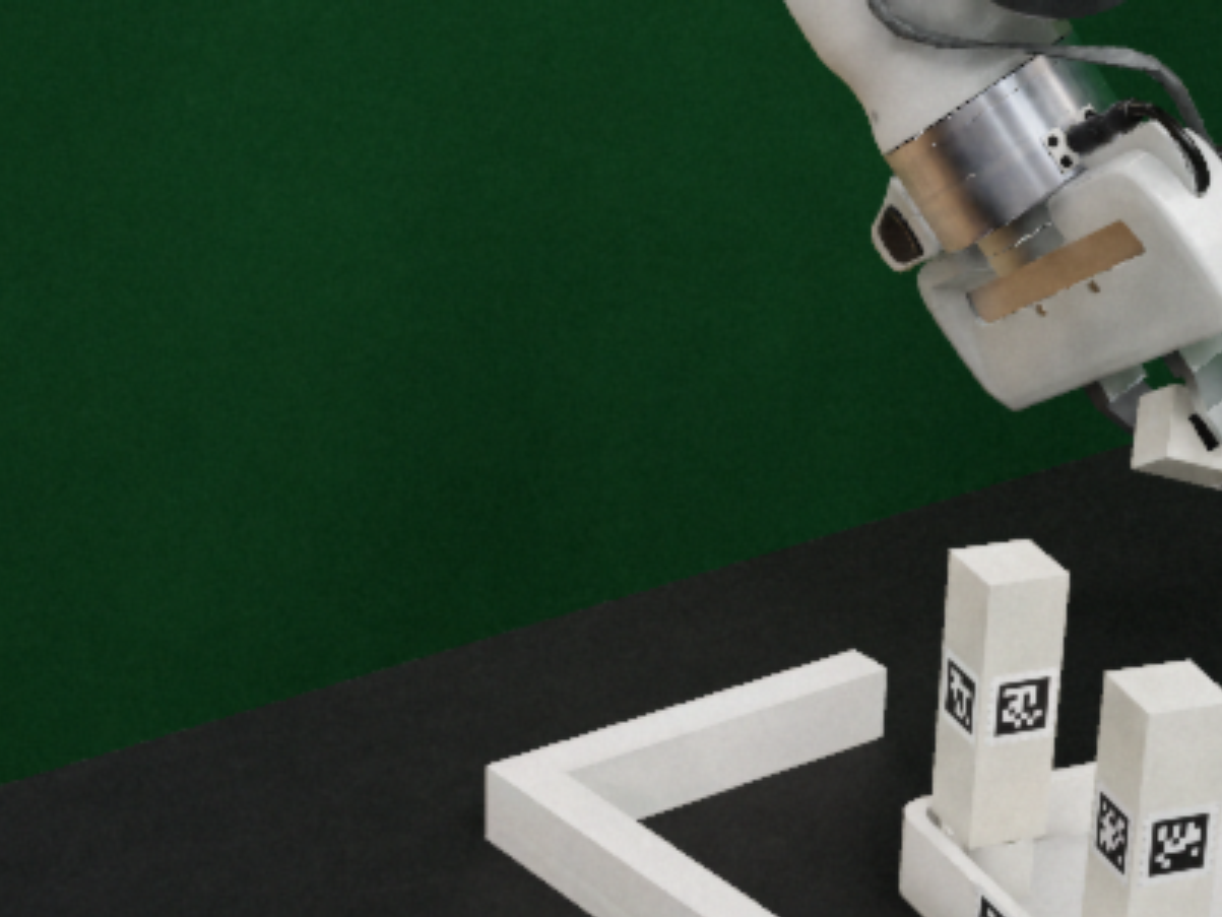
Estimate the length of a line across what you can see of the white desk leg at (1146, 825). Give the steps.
Real span ≈ 4.1 cm
Edges: (1091, 820), (1218, 833)
Span in pixels = √((1218 − 1091)² + (833 − 820)²) = 128 px
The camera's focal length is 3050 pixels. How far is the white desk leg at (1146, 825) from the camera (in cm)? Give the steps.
Distance from the camera = focal length × real span ÷ span in pixels = 3050 × 4.1 ÷ 128 = 97.7 cm
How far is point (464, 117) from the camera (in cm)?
211.3
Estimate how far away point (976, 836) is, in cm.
104.3
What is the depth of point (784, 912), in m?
1.060
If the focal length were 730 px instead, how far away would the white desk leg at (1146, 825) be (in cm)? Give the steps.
Distance from the camera = focal length × real span ÷ span in pixels = 730 × 4.1 ÷ 128 = 23.4 cm
